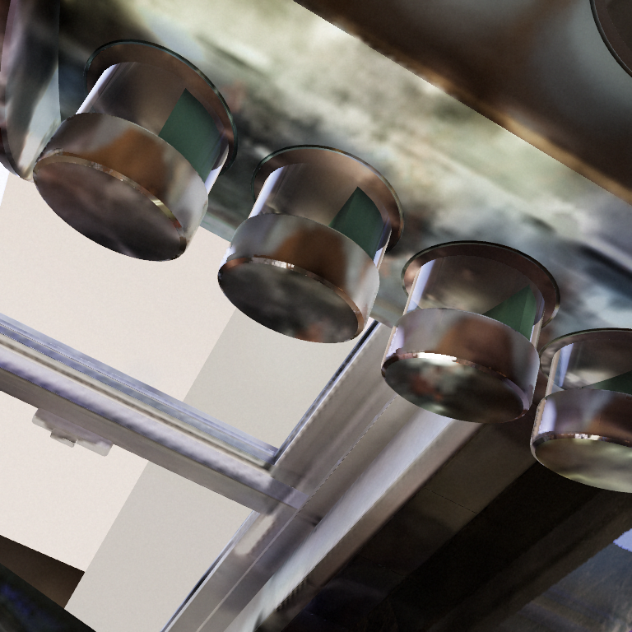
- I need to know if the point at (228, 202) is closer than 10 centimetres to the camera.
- No.
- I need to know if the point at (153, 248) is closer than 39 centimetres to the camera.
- Yes.
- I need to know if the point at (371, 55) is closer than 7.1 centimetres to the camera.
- No.
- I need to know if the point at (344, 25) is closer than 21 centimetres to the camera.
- Yes.
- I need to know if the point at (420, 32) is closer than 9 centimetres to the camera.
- No.
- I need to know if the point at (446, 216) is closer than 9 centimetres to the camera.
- No.
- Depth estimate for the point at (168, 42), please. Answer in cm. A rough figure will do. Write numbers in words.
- Eighteen centimetres.
